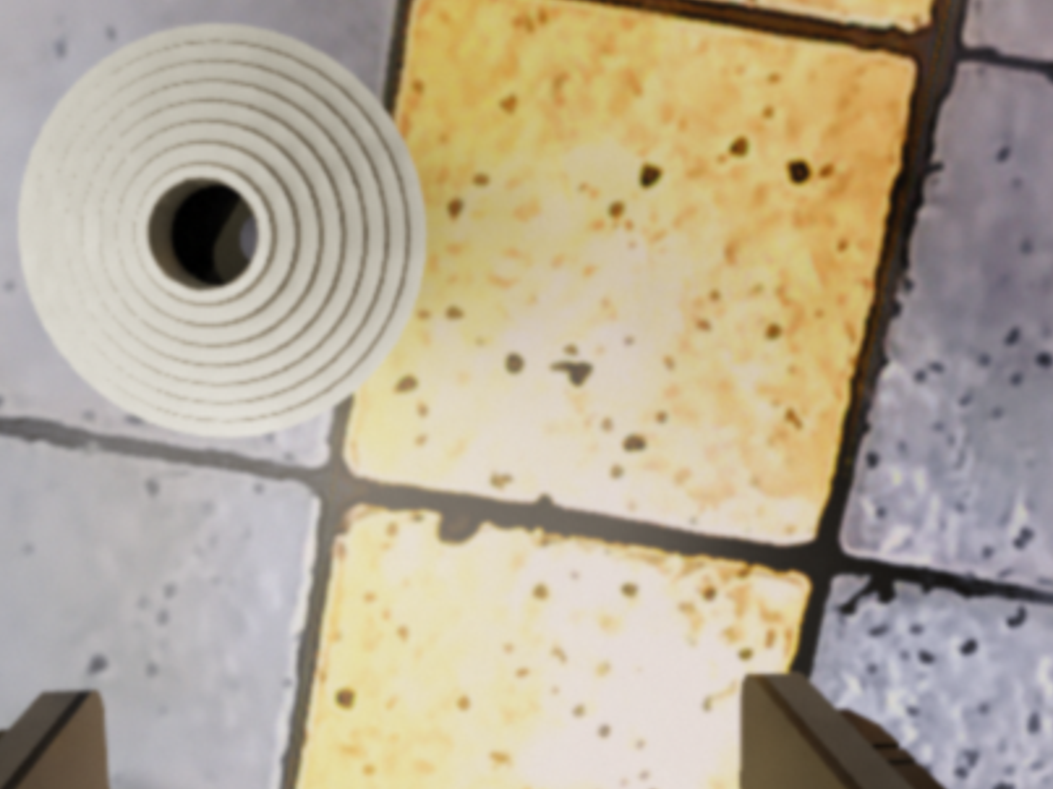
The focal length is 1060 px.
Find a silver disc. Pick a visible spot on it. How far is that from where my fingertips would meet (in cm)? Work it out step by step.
Where the fingertips would meet: at (422, 732), depth ~ 14.9 cm
Silver disc: at (103, 246), depth ~ 18.4 cm
Forward = object depth - fingertip depth = 18.4 - 14.9 = 3.5 cm
Right of the fingertips ~ -5.5 cm
Down from the fingertips ~ -7.3 cm
Distance = sqrt(forward**2 + right**2 + down**2) = sqrt(3.5**2 + (-5.5)**2 + (-7.3)**2) = 9.8 cm
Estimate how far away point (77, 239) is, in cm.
18.8
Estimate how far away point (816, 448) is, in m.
0.324
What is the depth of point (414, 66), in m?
0.310
